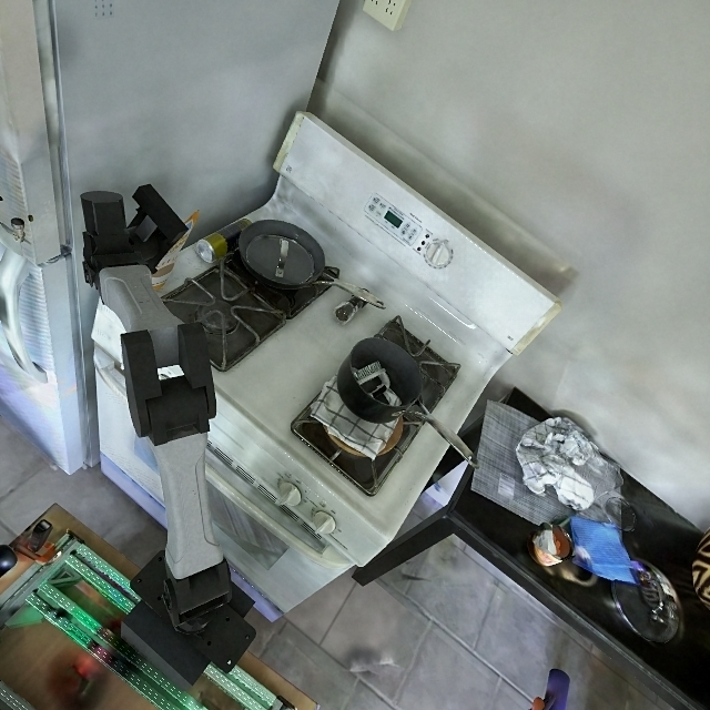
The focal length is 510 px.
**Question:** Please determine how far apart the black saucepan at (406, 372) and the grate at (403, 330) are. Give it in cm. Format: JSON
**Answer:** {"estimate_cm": 18.6}

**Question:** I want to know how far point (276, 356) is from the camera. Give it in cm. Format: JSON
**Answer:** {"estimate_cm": 110.4}

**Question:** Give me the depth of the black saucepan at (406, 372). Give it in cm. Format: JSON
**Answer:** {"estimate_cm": 108.5}

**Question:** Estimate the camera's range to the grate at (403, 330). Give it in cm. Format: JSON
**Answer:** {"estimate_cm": 124.3}

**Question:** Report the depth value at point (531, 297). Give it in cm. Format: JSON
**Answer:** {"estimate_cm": 113.3}

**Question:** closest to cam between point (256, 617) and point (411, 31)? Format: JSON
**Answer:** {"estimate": "point (411, 31)"}

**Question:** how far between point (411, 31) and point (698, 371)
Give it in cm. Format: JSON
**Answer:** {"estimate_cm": 106.8}

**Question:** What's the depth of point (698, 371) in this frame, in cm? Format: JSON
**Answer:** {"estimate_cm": 125.8}

